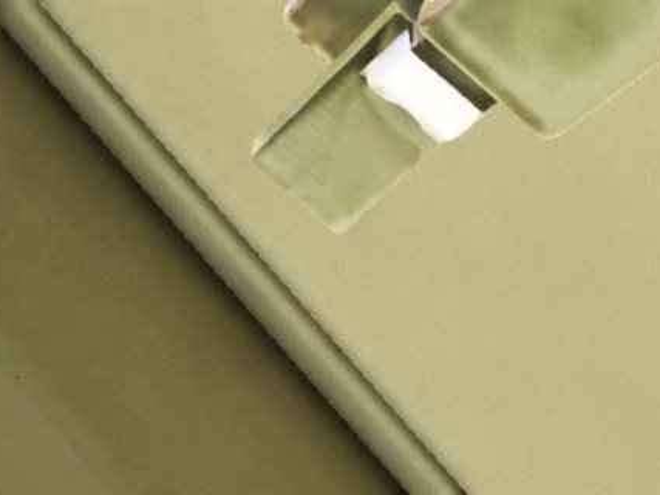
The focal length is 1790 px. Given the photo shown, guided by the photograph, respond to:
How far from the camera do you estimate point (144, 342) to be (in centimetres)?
46.0

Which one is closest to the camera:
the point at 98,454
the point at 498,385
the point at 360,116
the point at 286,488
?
the point at 360,116

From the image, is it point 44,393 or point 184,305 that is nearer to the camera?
point 44,393

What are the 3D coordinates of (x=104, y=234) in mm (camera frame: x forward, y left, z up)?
(472, 60, 3)

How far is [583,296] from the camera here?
54.1 centimetres

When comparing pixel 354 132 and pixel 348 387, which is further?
pixel 348 387

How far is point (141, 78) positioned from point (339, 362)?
93 millimetres

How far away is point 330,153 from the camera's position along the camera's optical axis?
302 mm

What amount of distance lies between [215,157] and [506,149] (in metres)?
0.12

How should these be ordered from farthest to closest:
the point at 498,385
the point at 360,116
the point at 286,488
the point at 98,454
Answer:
the point at 498,385, the point at 286,488, the point at 98,454, the point at 360,116

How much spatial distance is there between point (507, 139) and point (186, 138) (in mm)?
127

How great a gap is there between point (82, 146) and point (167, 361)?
0.07 m

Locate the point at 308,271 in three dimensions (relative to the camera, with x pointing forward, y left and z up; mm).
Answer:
(477, 6, -6)

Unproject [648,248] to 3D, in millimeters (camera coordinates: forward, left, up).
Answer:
(575, -102, 0)

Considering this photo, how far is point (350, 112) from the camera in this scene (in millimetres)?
298

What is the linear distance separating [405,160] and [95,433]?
0.16 meters

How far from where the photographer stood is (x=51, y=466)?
441 millimetres

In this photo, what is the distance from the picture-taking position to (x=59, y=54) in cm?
48.2

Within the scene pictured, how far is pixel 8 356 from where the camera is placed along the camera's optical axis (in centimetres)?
43.4

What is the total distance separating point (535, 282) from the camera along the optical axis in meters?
0.53

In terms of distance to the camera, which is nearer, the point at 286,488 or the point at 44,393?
the point at 44,393

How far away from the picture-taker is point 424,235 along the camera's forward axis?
51.3 centimetres

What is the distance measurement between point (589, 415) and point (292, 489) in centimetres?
9.9
